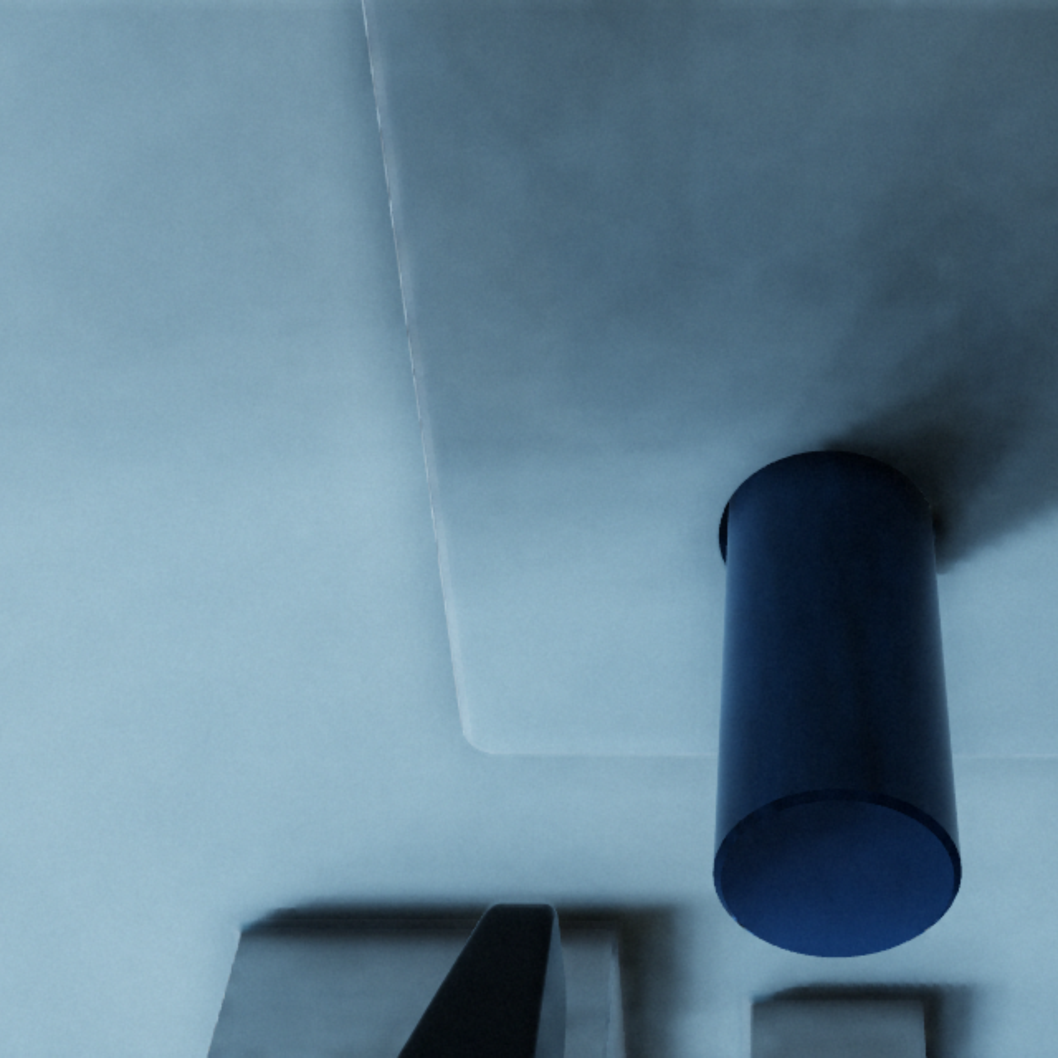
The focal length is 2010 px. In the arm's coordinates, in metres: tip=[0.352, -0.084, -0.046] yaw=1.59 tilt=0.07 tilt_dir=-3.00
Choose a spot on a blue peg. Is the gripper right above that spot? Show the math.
Blue peg: pixel (838, 878)
Where the gripper would land: (825, 883)
Gap right in the picture ≈ 0.001 m
Gap up in the picture ≈ 0.000 m
Picture right, in the arm's axes = (cos(yaw), sin(yaw)) = (cos(1.59), sin(1.59)) = (-0.019, 1.000)
Picture up, in the arm's axes = (-sin(yaw), cos(yaw)) = (-1.000, -0.019)
Move = gap right · picture right + gap up · picture up = 0.001 · (-0.019, 1.000) + 0.000 · (-1.000, -0.019) = (0.000, 0.001) m
Goal = tip + move = (0.352, -0.084) + (0.000, 0.001) = (0.352, -0.083) m
Length of the move = √(0.000² + 0.001²) = 0.001 m
Lined up (within 0.02 m)? 0.001 < 0.02, so yes
